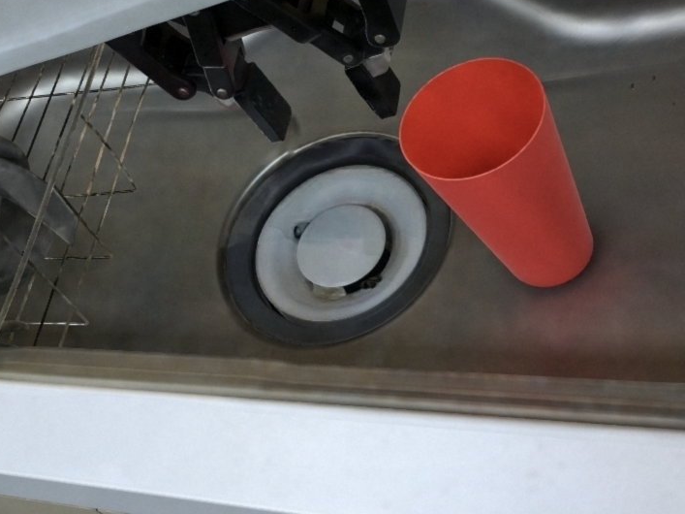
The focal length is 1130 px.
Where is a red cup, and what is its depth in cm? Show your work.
Position in the image: (507, 116)
Endpoints: (460, 218), (555, 128)
Size in the image = √((555 - 460)² + (218 - 128)²) = 131 px
Actual size ≈ 8.0 cm
Depth = focal length · actual size / size in the image = 1130 · 8.0 / 131 = 69.0 cm
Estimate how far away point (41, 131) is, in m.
1.086
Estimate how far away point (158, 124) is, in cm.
101.6
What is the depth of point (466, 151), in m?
0.731
